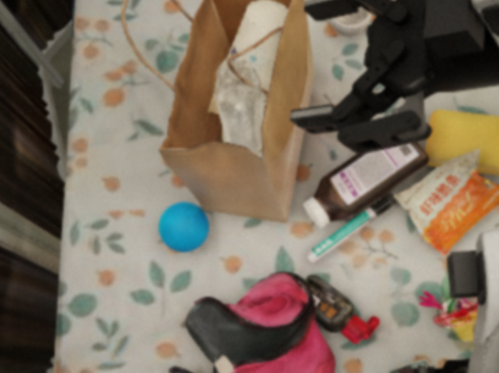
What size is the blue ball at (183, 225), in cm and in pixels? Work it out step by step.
Real span ≈ 6.1 cm
Edges: (183, 201), (183, 252)
Span in the image = 252 − 201 = 51 px
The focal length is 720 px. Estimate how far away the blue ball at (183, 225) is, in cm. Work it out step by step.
Depth = focal length × real span ÷ span in the image = 720 × 6.1 ÷ 51 = 86.1 cm
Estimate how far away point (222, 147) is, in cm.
70.4
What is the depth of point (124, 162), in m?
0.962
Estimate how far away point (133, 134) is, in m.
0.971
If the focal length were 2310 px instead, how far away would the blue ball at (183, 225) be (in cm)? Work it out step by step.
Depth = focal length × real span ÷ span in the image = 2310 × 6.1 ÷ 51 = 276.3 cm
